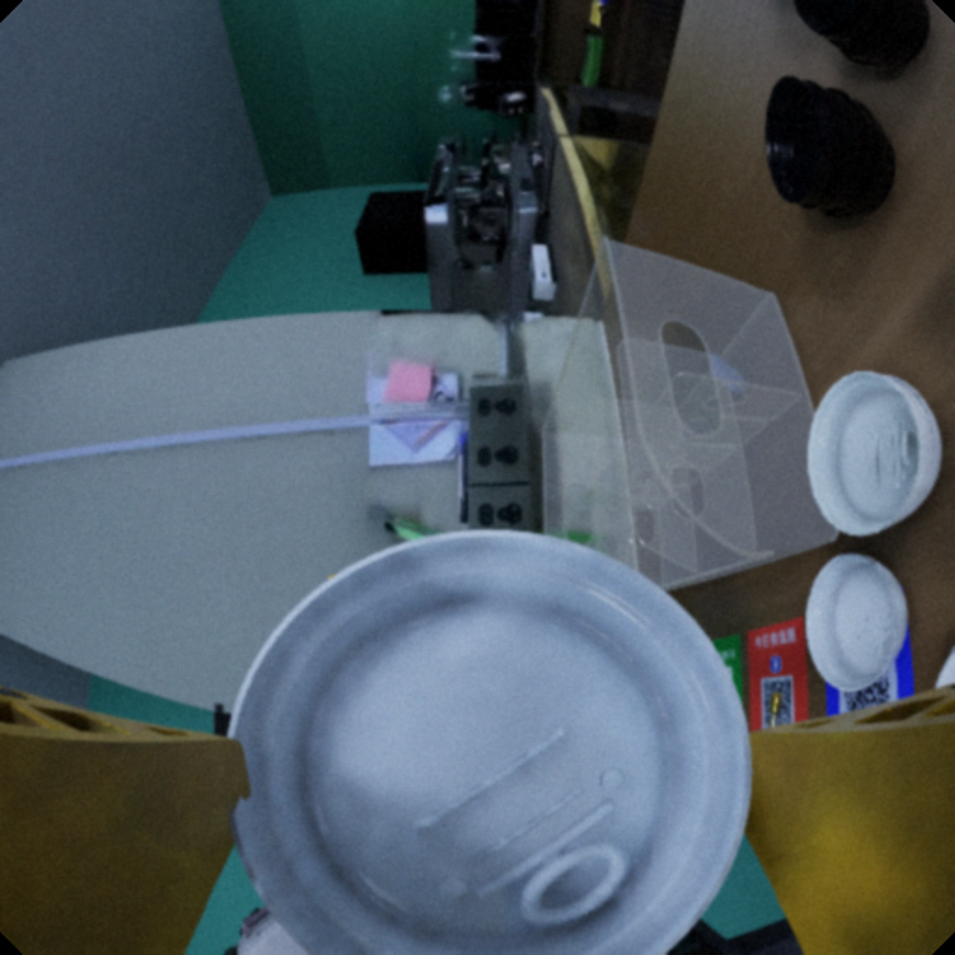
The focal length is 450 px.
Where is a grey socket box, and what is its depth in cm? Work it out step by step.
Location: (493, 480)
Edge pixels: (468, 458), (527, 458)
Size in pixels = 527 − 468 = 59 px
Physical size ≈ 8.5 cm
Distance from the camera = focal length × physical size ÷ size in pixels = 450 × 8.5 ÷ 59 = 64.8 cm
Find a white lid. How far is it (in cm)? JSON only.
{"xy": [409, 705], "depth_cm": 7.5}
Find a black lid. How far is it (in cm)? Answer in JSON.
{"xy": [847, 170], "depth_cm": 14.4}
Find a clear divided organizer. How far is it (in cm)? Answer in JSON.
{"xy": [683, 457], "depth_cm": 23.3}
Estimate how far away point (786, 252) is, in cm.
26.9
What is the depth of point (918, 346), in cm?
15.6
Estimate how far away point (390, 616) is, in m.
0.084
